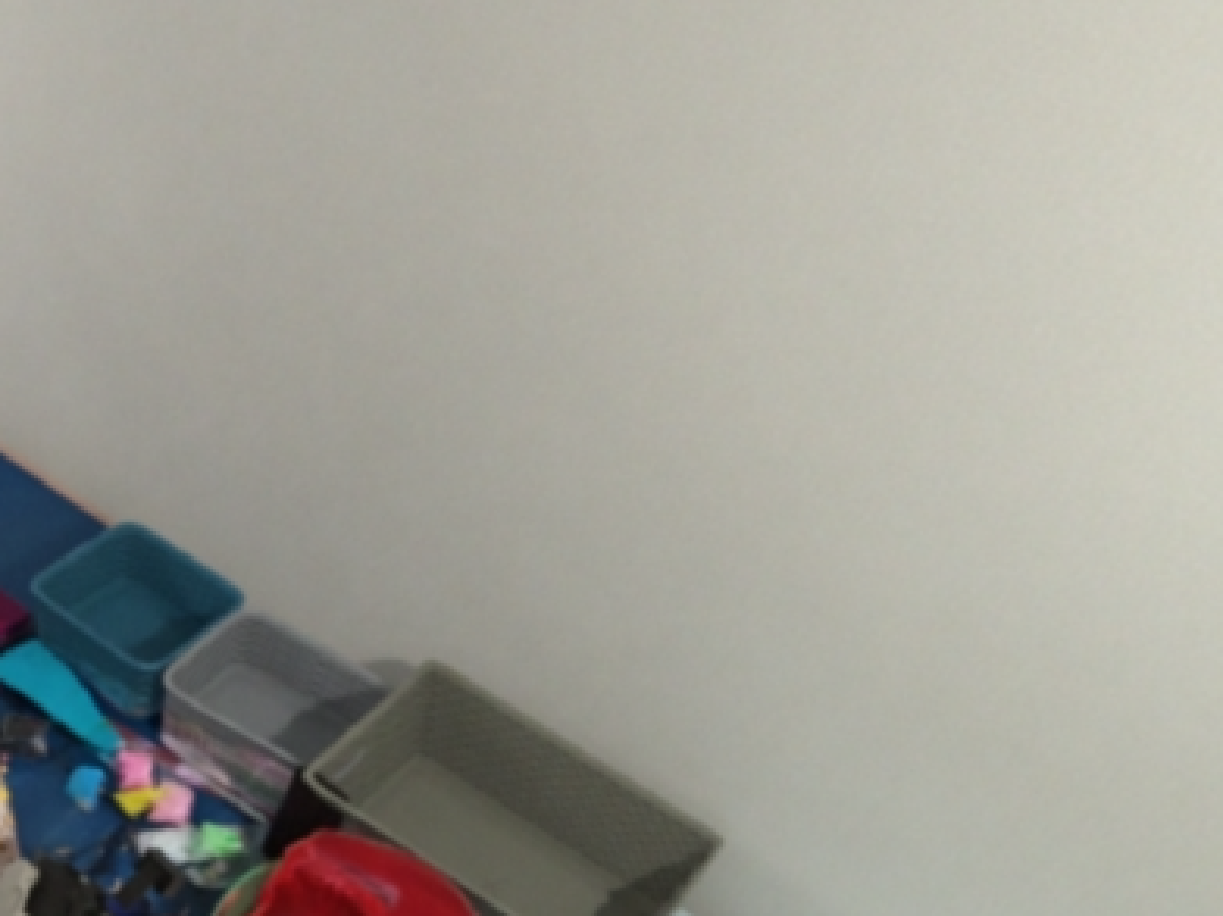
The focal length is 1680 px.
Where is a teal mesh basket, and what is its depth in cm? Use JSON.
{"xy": [104, 626], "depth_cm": 224.3}
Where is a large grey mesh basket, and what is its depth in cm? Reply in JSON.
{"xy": [477, 783], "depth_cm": 212.2}
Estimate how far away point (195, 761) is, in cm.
207.6
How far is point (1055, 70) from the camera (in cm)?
139.7
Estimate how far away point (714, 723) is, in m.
1.944
